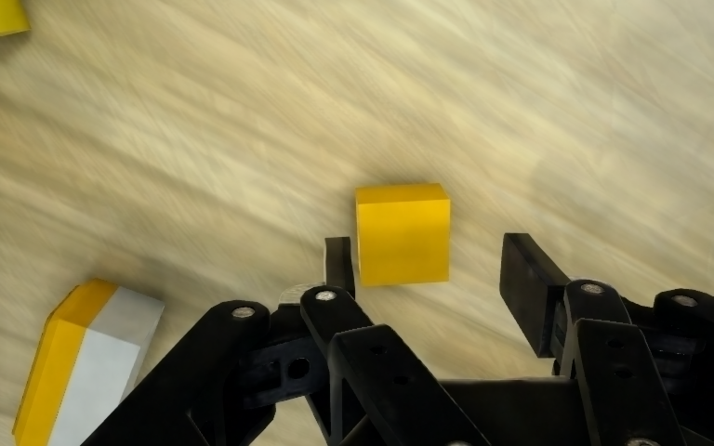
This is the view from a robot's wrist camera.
distance from the orange block seen at <411, 253> to point <305, 196>: 5 cm.
distance between point <587, 424> and point <658, 341>: 5 cm.
closer: the orange block seen at <411, 253> or point <239, 347>: Point <239, 347>.
point <466, 43> z-depth: 19 cm.
camera proximity point <658, 341> vs point <305, 196>: Point <658, 341>.
